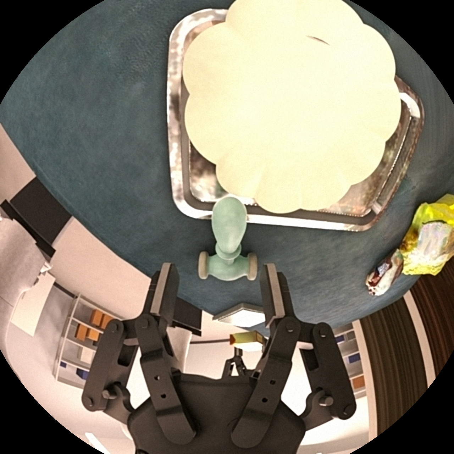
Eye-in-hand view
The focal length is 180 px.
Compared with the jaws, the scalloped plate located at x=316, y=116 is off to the right.
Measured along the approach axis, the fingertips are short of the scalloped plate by 2.8 inches.
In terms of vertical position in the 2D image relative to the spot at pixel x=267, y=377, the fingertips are further up.
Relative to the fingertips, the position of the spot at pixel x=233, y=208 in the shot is higher.
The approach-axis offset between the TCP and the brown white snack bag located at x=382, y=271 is 2.4 inches.
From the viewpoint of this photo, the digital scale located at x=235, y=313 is 13.5 inches away.
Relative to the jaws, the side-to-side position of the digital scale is 0.9 inches right.
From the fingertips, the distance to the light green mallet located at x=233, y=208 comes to 1.9 inches.
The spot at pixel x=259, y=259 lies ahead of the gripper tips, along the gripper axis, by 3.3 inches.
